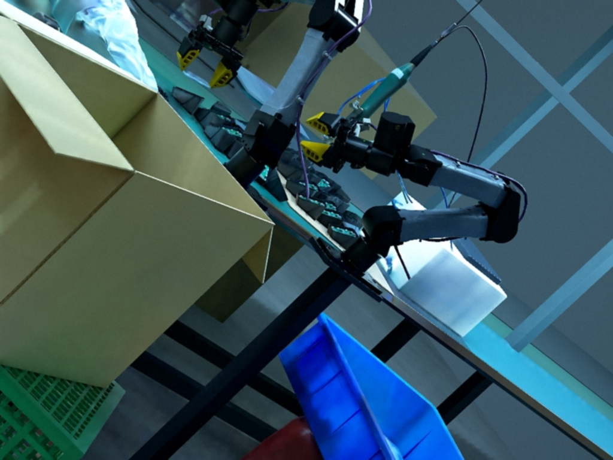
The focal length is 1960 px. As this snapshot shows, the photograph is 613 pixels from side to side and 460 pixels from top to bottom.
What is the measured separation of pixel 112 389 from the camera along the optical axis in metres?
3.572

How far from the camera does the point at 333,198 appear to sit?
179.13 inches

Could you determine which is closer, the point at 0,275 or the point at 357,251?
the point at 0,275

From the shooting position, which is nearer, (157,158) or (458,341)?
(157,158)

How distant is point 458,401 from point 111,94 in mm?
2094

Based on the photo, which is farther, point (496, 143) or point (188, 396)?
point (496, 143)

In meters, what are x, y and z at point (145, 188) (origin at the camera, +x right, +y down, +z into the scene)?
(-0.252, -0.065, 3.081)

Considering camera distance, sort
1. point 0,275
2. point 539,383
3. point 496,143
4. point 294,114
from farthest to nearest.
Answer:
point 496,143 > point 539,383 > point 294,114 > point 0,275

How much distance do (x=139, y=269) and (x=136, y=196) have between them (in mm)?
231

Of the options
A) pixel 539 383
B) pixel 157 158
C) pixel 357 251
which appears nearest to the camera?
pixel 157 158

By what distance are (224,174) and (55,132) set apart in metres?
0.671

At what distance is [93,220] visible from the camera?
3.053 m

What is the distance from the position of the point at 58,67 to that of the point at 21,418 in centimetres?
69.7

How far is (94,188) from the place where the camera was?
3043 millimetres

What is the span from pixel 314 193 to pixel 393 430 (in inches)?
23.05

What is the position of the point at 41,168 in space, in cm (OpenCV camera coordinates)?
(-41.8, -9.7, 308.7)

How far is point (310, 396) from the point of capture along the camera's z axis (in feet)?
13.624

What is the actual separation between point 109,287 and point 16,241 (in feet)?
0.764

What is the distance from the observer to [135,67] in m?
3.813

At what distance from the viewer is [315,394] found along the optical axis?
13.606ft

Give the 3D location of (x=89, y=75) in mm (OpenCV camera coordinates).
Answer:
(-378, -268, 3419)

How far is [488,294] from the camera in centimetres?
471.7

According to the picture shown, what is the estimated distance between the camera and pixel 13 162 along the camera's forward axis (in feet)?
10.199
